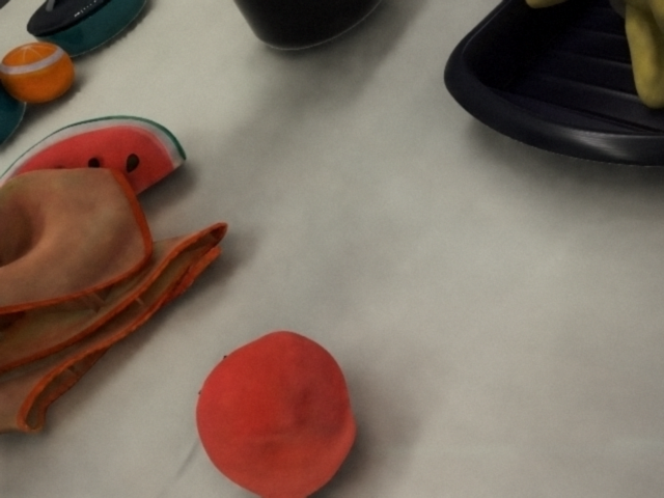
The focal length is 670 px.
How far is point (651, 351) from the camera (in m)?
0.220
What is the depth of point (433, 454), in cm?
22.9
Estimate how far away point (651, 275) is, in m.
0.238
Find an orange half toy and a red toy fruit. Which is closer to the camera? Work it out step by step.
Orange half toy: pixel (25, 68), depth ≈ 53.4 cm
Red toy fruit: pixel (302, 427), depth ≈ 20.6 cm
Comparison: 20.6 < 53.4
Answer: red toy fruit
